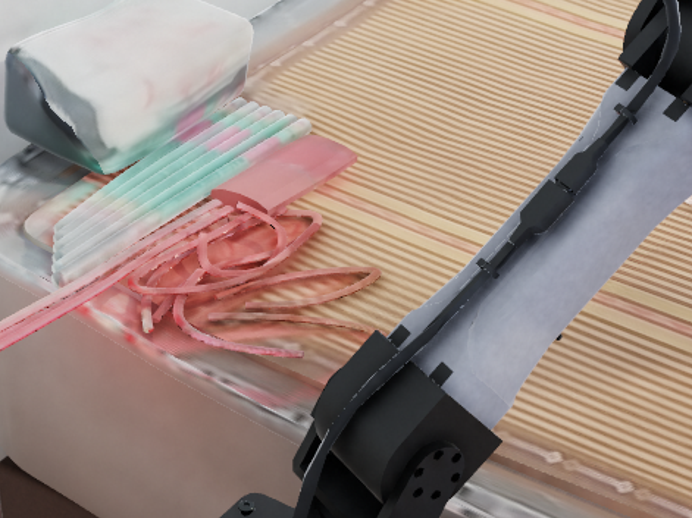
Question: Can you tell how far the white bag near [179, 41] is from the camera (centimetres)? Spell it out.
Answer: One hundred forty-four centimetres

Question: Estimate depth: the spot at [122, 505]. [centimetres] Spell it out.
Answer: One hundred thirty-four centimetres

Question: Pick the nearer of the spot at [403, 308] and the spot at [472, 138].
Answer: The spot at [403, 308]

Question: What's the difference between how far the spot at [463, 236] is and how far the spot at [589, 132] is from the camera (centimetres)? Spell it out.
Answer: Thirty-six centimetres

Question: Depth reading at the spot at [169, 229] (centimetres)? Spell it out.
Answer: One hundred thirty-one centimetres

Question: please estimate depth for the spot at [100, 263]
[centimetres] Spell it out.
Answer: One hundred twenty-seven centimetres

